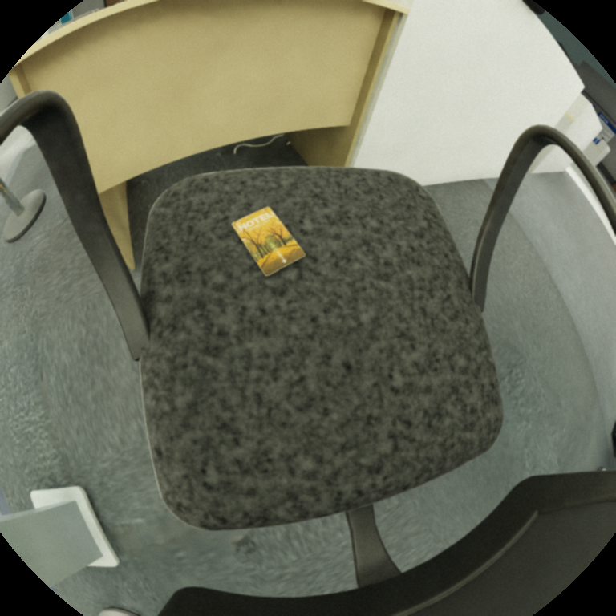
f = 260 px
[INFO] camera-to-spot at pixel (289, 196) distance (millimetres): 329
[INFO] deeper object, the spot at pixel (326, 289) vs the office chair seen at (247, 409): spot at pixel (326, 289)
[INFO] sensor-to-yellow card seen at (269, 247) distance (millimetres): 297
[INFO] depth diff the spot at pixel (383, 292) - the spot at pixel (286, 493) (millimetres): 99
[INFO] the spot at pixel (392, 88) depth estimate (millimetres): 515
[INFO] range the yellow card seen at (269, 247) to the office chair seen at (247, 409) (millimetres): 179
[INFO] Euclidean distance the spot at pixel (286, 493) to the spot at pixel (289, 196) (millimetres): 346
